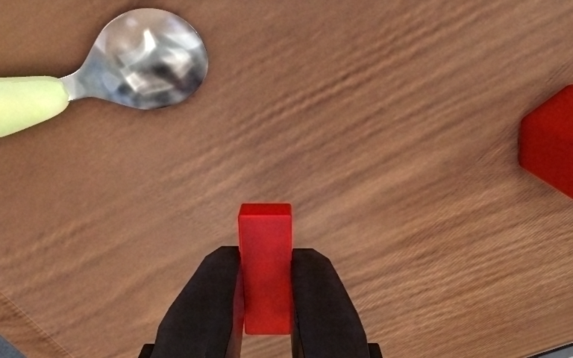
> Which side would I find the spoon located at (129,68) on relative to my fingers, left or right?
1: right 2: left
2: left
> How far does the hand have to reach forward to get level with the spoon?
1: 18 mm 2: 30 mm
2: 30 mm
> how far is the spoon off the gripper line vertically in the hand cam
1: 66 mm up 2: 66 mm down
1: 66 mm up
